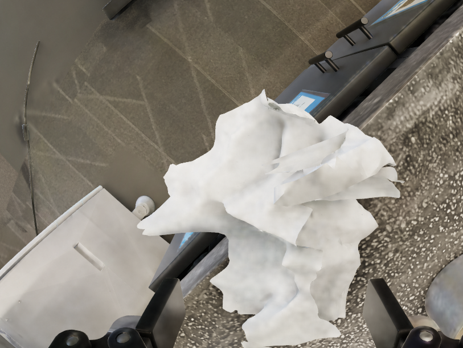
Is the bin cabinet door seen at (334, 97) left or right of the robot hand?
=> I'd say right.
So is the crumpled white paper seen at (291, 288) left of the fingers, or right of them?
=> The crumpled white paper seen at (291, 288)? right.
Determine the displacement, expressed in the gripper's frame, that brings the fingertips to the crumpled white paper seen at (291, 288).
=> In the end effector's own frame, reaching the crumpled white paper seen at (291, 288) takes a move of 10 millimeters right, 17 millimeters down and 21 millimeters forward.
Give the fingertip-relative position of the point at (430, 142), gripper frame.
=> About 91 millimeters right, 66 millimeters up and 35 millimeters forward.
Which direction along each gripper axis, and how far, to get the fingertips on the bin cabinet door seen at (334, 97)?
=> In the end effector's own frame, reaching the bin cabinet door seen at (334, 97) takes a move of 68 millimeters right, 95 millimeters up and 212 millimeters forward.
